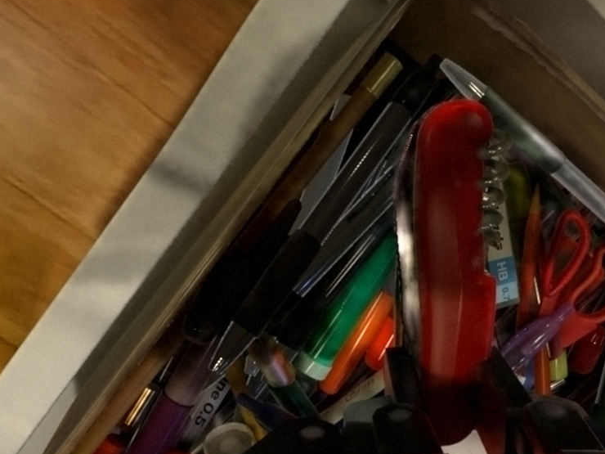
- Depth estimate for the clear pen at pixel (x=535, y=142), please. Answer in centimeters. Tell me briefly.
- I'd estimate 20.7 cm.
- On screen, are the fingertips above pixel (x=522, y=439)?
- Yep.
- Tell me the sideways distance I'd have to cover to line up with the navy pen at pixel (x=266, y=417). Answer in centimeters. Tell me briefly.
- 5.5 cm left.
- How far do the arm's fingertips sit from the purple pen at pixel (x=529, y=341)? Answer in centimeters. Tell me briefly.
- Around 8.8 cm to the purple pen at pixel (x=529, y=341).
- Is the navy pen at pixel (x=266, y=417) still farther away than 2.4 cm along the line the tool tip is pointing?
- Yep
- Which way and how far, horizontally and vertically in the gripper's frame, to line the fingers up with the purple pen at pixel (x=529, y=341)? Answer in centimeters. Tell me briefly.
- Go 5.0 cm right and 1.5 cm down.
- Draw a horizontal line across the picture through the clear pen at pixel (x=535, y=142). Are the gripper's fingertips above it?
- Nope.
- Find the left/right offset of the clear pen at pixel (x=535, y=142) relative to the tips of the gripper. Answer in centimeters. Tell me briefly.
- Roughly 4.0 cm right for the clear pen at pixel (x=535, y=142).
